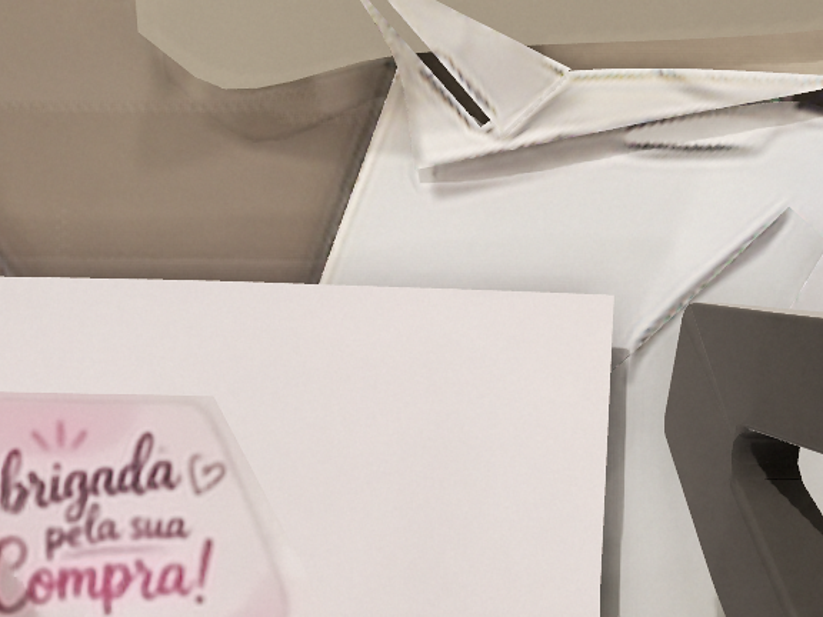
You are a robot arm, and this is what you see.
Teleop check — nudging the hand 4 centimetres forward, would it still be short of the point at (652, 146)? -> no
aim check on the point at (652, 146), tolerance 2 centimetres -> no
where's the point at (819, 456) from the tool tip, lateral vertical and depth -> 7.2 centimetres to the right; 2.0 centimetres down; 1.7 centimetres forward
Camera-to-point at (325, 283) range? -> around 12.2 centimetres
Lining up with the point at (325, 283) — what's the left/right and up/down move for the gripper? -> 1.1 centimetres to the right; 0.1 centimetres up
